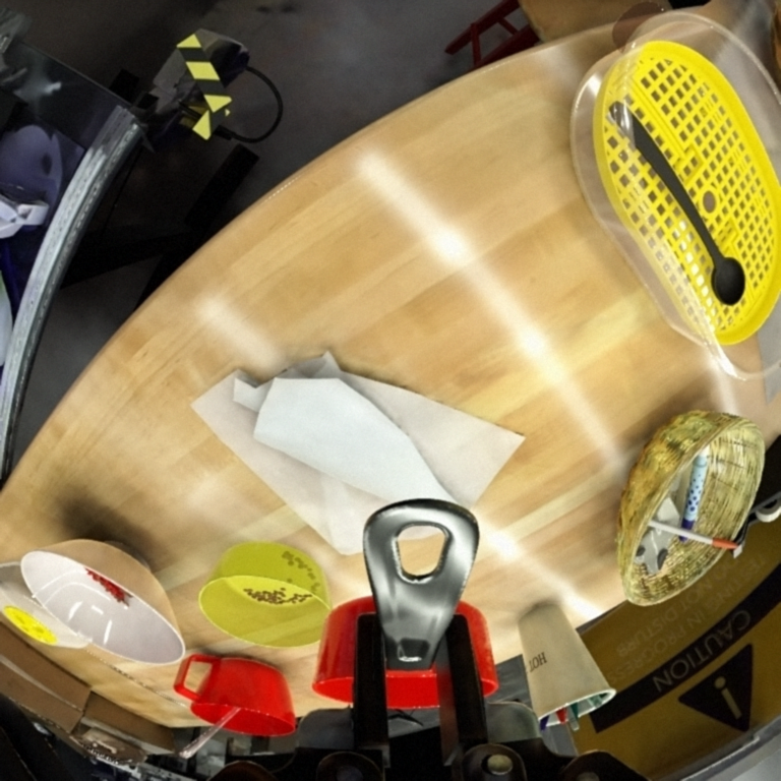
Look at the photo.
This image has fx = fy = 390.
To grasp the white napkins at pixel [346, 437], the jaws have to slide left.
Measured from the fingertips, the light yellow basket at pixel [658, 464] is 25.8 cm away.
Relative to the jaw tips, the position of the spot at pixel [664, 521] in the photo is higher.
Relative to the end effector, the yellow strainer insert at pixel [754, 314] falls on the right.
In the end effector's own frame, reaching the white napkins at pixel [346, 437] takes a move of 3.4 cm left, 2.7 cm down and 16.1 cm forward.
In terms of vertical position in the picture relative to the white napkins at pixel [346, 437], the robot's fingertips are further down.
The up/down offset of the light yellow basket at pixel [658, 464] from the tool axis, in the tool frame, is 5.2 cm down.
